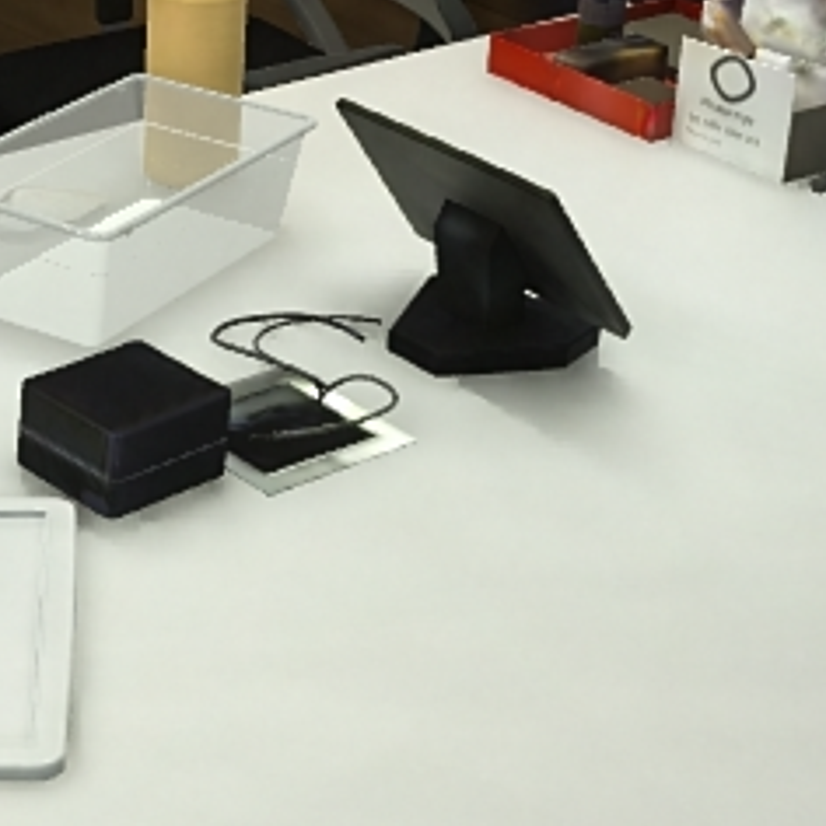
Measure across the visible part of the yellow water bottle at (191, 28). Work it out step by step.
Actual size: about 9.0 cm
Edges: (147, 27), (244, 31)
Apparent size = sqrt((244 - 147)^2 + (31 - 27)^2) = 97 px
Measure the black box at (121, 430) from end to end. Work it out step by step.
Actual size: about 16.8 cm
Edges: (21, 466), (230, 391)
Apparent size = sqrt((230 - 21)^2 + (466 - 391)^2) = 222 px
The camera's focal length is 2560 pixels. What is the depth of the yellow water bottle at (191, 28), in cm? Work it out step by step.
Depth = focal length * actual size / apparent size = 2560 * 9.0 / 97 = 237.5 cm
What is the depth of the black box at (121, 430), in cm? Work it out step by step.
Depth = focal length * actual size / apparent size = 2560 * 16.8 / 222 = 193.7 cm
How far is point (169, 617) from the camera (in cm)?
173.0
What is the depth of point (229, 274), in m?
2.246
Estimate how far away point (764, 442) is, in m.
1.986
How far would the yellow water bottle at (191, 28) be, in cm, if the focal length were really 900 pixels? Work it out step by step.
Depth = focal length * actual size / apparent size = 900 * 9.0 / 97 = 83.5 cm
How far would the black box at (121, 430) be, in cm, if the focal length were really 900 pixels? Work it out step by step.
Depth = focal length * actual size / apparent size = 900 * 16.8 / 222 = 68.1 cm
